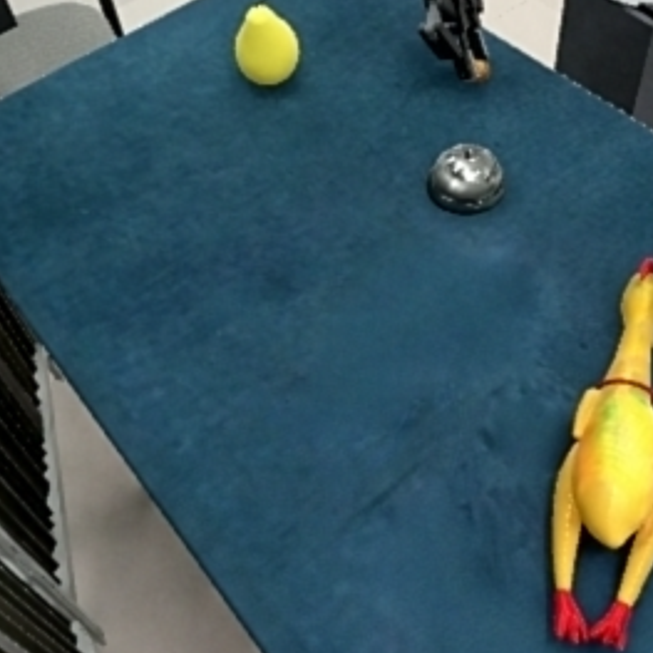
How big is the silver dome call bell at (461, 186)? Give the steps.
Actual size ≈ 7.1 cm
Edge pixels: (440, 208), (492, 156)
Size in the image = √((492 - 440)² + (208 - 156)²) = 74 px
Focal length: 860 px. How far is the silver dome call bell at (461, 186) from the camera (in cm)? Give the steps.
Depth = focal length × actual size / size in the image = 860 × 7.1 / 74 = 82.5 cm
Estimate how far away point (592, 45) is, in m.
1.103
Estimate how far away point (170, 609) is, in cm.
136.0
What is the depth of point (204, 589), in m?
1.375
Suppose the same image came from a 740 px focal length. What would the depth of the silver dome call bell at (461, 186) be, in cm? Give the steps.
Depth = focal length × actual size / size in the image = 740 × 7.1 / 74 = 71.0 cm
